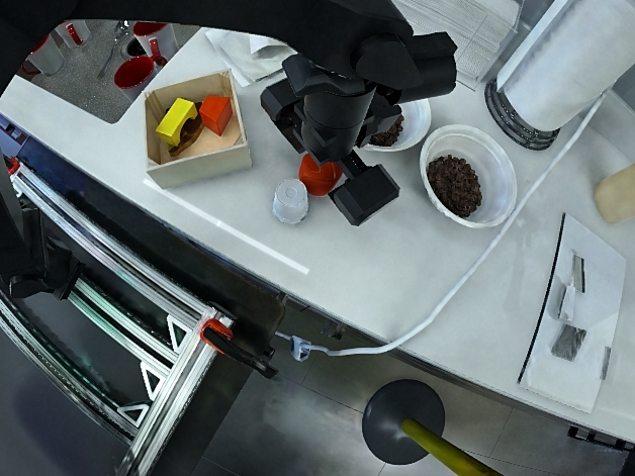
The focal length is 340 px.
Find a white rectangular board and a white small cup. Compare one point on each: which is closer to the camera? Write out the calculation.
White rectangular board: at (577, 269), depth ≈ 45.3 cm
White small cup: at (288, 196), depth ≈ 40.3 cm
Depths: 40.3 < 45.3
Answer: white small cup
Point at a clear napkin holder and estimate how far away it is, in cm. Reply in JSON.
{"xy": [474, 60], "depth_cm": 47.4}
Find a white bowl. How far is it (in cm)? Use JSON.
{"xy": [504, 176], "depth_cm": 44.4}
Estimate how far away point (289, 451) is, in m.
1.11
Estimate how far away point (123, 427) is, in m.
0.35
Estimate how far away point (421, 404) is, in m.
1.15
